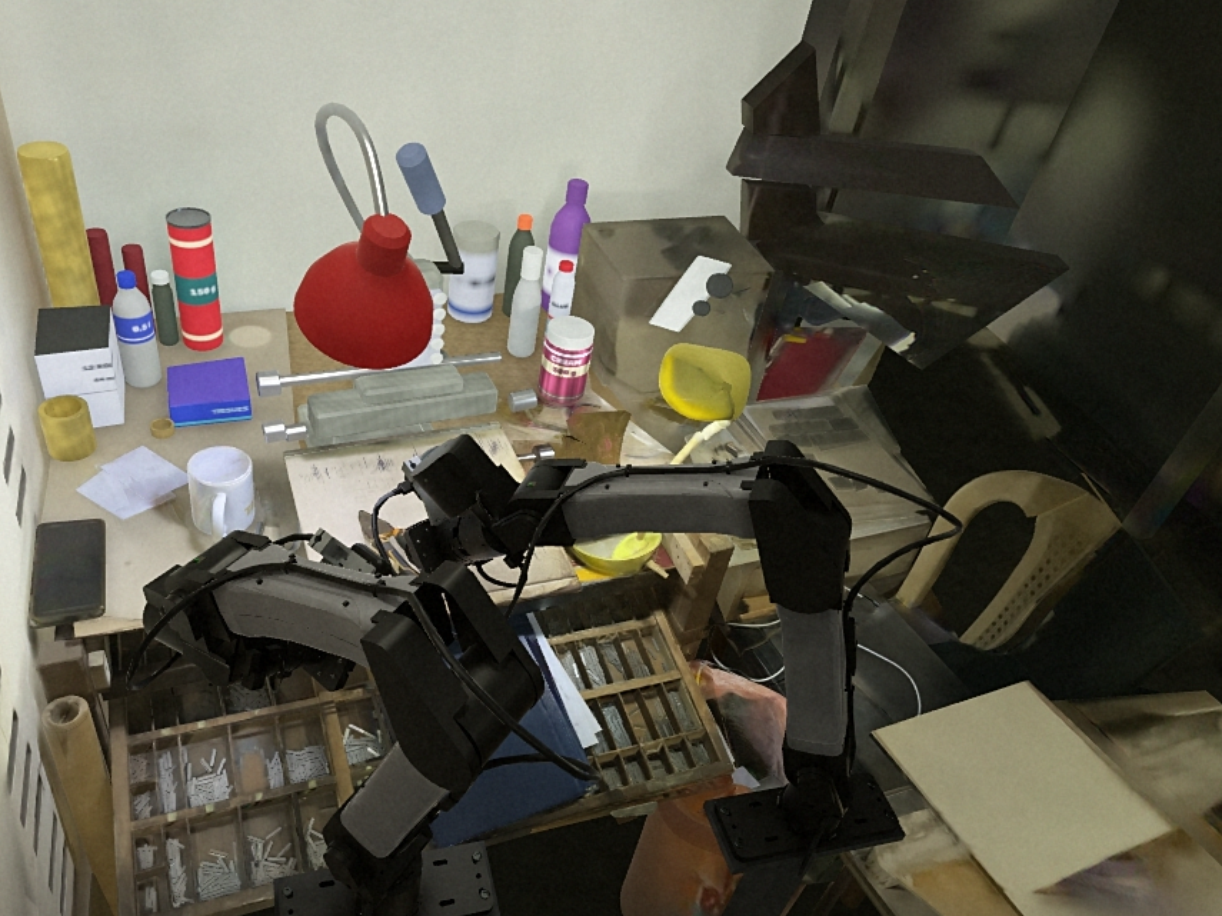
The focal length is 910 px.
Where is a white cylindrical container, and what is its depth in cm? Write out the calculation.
Position in the image: (472, 242)
Edge pixels: (469, 322), (477, 220)
Size in the image = √((477 − 469)² + (322 − 220)²) = 102 px
True size ≈ 19.2 cm
Depth = focal length × true size / size in the image = 910 × 19.2 / 102 = 171.3 cm
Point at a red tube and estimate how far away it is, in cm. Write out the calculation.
Position in the image: (196, 277)
Edge pixels: (187, 207), (202, 351)
Size in the image = √((202 − 187)² + (351 − 207)²) = 145 px
True size ≈ 23.9 cm
Depth = focal length × true size / size in the image = 910 × 23.9 / 145 = 150.0 cm
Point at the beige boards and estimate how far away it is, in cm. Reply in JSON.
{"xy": [1044, 795], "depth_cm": 118.9}
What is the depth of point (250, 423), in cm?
142.7
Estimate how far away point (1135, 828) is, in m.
1.165
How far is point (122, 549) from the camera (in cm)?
119.3
